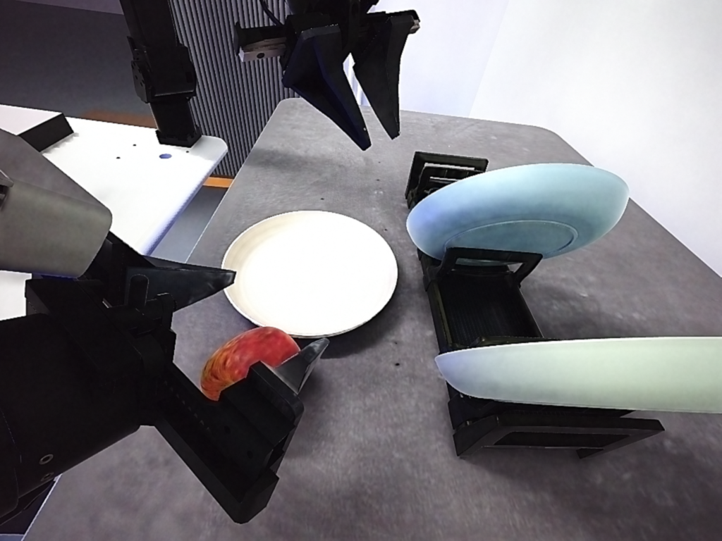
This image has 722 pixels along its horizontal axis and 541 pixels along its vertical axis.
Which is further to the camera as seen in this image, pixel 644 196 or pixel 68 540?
pixel 644 196

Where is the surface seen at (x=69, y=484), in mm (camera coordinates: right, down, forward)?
(-203, 150, 205)

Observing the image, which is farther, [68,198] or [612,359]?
[612,359]

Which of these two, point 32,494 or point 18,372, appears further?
point 32,494

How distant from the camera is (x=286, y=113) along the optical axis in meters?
0.720

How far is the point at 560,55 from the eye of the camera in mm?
845

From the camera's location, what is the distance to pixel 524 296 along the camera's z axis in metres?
0.377

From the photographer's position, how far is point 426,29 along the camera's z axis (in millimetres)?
1220

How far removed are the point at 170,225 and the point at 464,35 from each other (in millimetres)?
1421

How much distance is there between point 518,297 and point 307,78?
31.7 cm

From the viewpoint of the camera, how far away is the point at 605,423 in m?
0.194

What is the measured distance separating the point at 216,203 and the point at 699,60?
71.48 inches

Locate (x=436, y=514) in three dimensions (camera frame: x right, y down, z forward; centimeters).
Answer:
(5.5, 17.9, 21.5)

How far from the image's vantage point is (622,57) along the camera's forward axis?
64.7cm

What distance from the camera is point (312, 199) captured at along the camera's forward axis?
47.7 centimetres

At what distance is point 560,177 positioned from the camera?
212mm

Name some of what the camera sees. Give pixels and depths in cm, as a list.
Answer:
- white plate (333, 252): 38.8 cm
- green plate (656, 386): 11.6 cm
- blue plate (593, 206): 22.4 cm

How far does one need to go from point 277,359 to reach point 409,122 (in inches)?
28.84
